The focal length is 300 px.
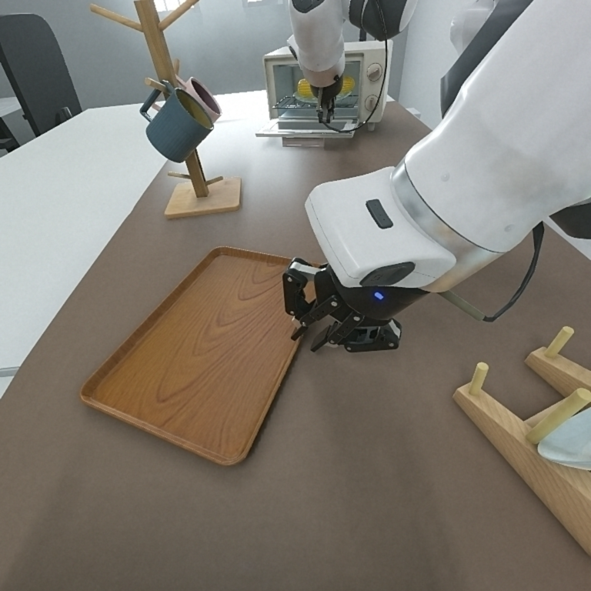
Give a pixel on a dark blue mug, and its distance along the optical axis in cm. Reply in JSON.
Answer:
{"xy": [175, 117], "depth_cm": 50.4}

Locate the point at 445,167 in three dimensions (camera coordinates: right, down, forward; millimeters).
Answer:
(78, -67, 158)

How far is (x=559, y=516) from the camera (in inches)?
9.43

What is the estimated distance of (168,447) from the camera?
30.7 centimetres

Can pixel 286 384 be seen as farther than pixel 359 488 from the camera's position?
Yes

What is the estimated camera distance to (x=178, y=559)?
0.244 metres

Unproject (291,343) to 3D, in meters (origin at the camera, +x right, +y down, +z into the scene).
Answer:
(-0.005, 0.060, 0.381)

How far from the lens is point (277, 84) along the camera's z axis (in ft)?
3.134

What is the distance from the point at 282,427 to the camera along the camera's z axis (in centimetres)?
31.3

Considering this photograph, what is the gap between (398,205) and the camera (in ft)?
0.590

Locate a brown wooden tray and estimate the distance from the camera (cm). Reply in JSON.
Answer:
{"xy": [211, 380], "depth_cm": 35.2}

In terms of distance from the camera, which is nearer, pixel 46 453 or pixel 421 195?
pixel 421 195

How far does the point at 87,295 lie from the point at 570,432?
60.9cm

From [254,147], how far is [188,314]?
2.279 ft

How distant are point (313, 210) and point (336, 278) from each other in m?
0.081

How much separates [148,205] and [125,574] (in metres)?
0.647

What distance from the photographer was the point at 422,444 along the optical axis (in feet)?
0.955

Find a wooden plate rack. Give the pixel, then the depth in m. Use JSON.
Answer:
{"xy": [519, 451], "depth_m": 0.256}

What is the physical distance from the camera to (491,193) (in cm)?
14.9

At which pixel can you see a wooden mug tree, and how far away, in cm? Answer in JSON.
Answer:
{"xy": [219, 202], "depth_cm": 66.2}

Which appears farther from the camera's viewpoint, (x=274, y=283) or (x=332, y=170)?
(x=332, y=170)
